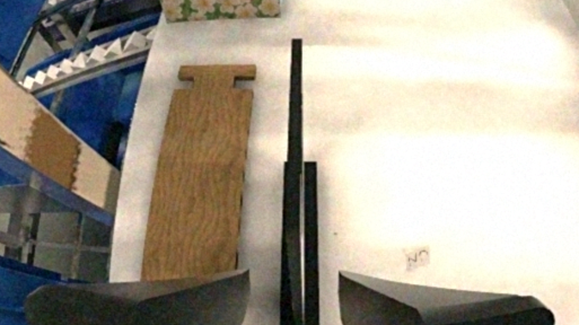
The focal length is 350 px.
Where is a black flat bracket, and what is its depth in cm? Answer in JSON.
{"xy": [296, 268], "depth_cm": 13.0}
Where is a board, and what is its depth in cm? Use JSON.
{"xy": [209, 177], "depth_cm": 25.3}
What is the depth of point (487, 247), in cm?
23.8
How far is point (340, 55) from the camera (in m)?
0.312
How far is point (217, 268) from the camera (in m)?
0.224
